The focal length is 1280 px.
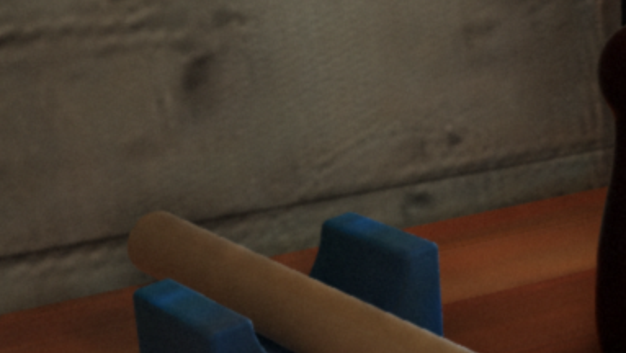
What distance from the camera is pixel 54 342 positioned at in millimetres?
309

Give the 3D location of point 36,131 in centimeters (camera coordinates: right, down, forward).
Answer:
(-6.8, -1.1, 31.6)

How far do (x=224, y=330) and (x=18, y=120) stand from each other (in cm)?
10.0

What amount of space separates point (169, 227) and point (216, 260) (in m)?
0.023

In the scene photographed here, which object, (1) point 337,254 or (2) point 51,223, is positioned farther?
(2) point 51,223

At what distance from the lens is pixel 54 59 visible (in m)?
0.312

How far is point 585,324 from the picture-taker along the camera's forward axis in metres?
0.296

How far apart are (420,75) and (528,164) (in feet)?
0.147

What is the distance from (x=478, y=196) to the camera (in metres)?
0.364

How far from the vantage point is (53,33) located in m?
0.310

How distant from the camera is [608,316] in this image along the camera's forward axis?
10.71 inches

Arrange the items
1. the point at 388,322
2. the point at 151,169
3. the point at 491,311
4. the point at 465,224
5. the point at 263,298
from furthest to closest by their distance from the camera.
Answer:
1. the point at 465,224
2. the point at 151,169
3. the point at 491,311
4. the point at 263,298
5. the point at 388,322

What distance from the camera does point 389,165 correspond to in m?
0.352

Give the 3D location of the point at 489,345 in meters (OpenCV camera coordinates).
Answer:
(0.040, 0.038, 0.290)

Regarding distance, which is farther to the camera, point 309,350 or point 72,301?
point 72,301

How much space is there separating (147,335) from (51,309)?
0.074 metres

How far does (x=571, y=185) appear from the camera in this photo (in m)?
0.374
